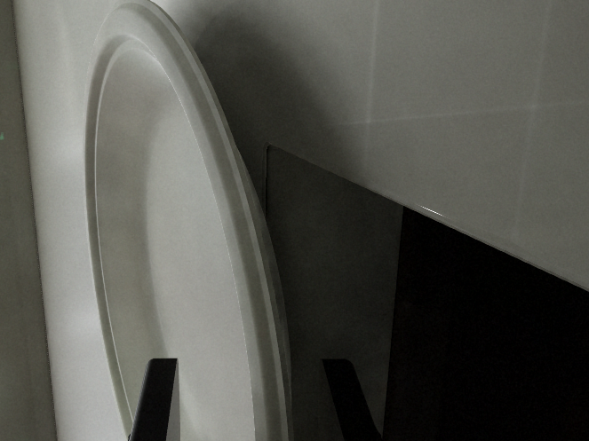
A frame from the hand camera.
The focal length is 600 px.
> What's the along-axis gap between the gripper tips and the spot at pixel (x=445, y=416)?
1.7 cm
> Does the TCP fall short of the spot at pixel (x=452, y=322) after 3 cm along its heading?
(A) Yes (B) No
B
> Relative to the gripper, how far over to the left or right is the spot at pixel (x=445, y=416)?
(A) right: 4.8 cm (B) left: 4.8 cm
A
